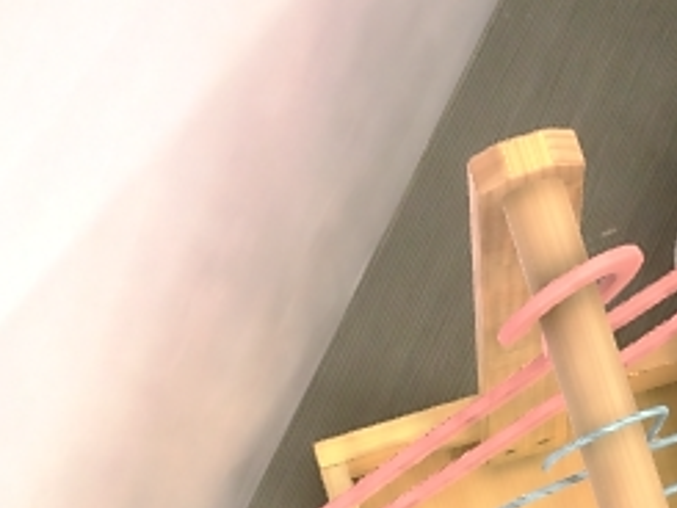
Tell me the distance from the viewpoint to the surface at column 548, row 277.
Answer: 4.5 feet
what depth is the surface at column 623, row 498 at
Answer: 4.4 feet
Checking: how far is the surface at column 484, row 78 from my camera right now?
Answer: 6.6 feet
